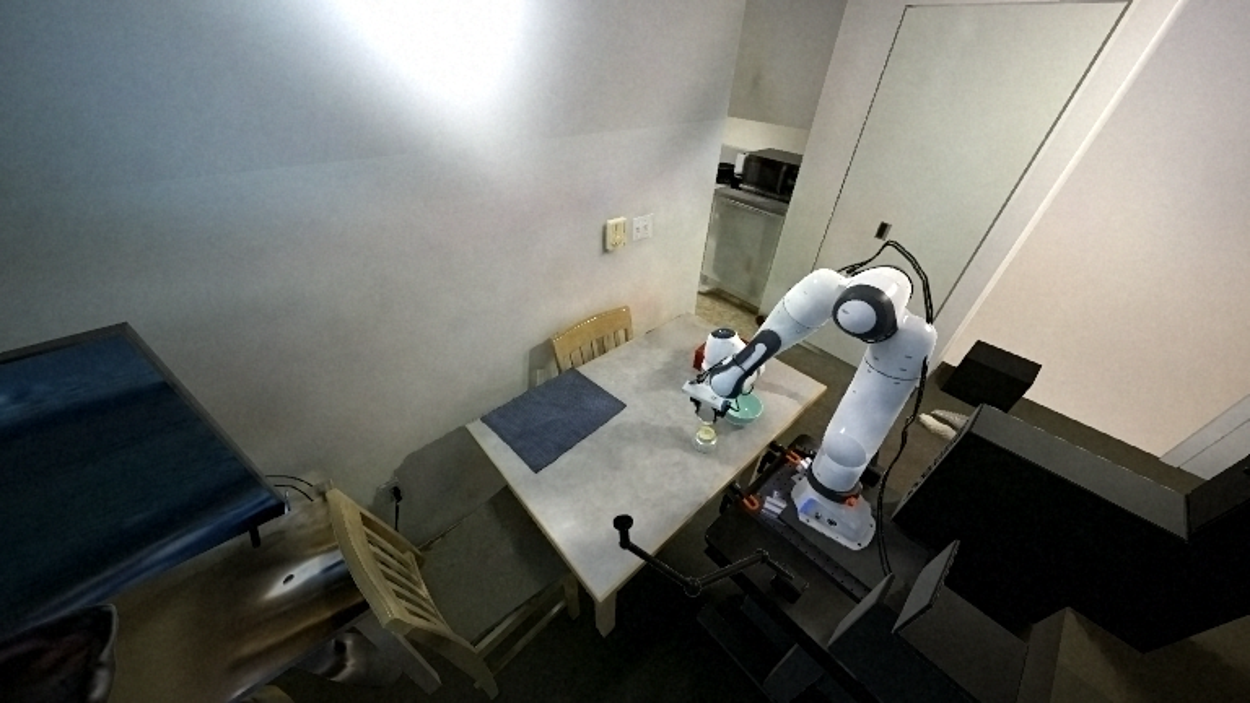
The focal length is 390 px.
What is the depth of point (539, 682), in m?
1.432
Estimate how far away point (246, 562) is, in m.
1.046
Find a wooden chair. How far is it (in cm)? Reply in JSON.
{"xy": [505, 552], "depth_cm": 135.4}
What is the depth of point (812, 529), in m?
1.090
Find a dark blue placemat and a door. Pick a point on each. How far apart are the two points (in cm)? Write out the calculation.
Dark blue placemat: pixel (529, 422), depth: about 141.2 cm
Door: pixel (956, 192), depth: about 211.0 cm
Difference in the image plane: about 238.6 cm
Depth difference = 211.0 - 141.2 = 69.8 cm
Distance = sqrt(difference in the image plane^2 + depth difference^2) = sqrt(238.6^2 + 69.8^2) = 248.6 cm
